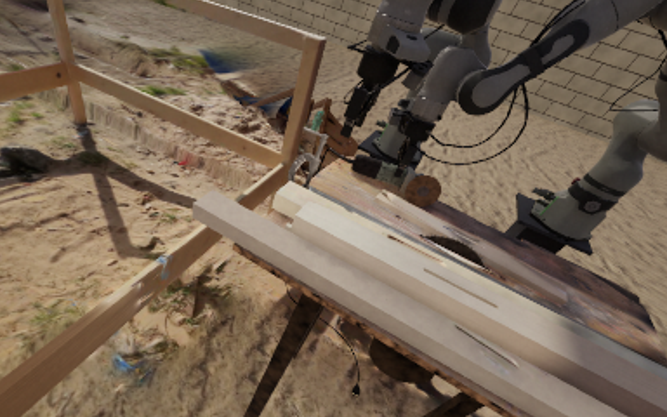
Measured from the camera, the surface at 593,287 is 1055 millimeters away.
From the lens, the surface at 202,9 is about 1685 millimeters away.
The camera depth at the light wooden plank near 577,358 is 647 millimeters.
The camera depth at the surface at 389,39 is 658 millimeters.
